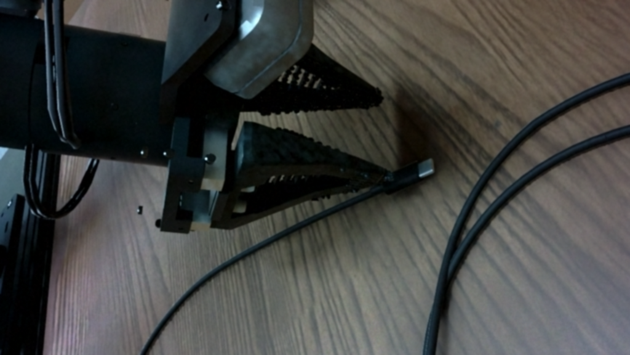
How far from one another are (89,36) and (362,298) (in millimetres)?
178

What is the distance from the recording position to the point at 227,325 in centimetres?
37.2

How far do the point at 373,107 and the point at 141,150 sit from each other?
0.494 feet

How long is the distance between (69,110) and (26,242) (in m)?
0.519

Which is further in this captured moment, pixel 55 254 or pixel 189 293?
pixel 55 254

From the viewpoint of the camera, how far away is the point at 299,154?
0.248 m

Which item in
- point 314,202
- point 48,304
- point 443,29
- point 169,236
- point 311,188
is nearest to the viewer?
point 311,188

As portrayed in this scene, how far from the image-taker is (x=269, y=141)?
24.0 cm

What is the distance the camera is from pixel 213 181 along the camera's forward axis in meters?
0.233

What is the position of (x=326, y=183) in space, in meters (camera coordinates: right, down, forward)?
(0.005, 0.003, 0.283)

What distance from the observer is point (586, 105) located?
9.90 inches

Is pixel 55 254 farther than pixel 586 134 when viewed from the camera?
Yes

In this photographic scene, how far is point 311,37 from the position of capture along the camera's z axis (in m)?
0.196

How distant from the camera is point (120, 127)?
0.797 feet

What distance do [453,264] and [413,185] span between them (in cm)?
5.5

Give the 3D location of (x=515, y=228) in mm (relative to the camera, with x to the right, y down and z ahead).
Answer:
(86, 22, 253)

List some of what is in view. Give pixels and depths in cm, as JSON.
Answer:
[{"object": "black charging cable", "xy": [431, 344], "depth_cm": 24.7}, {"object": "small black usb plug", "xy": [407, 179], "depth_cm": 30.0}]

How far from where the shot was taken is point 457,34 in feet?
1.062
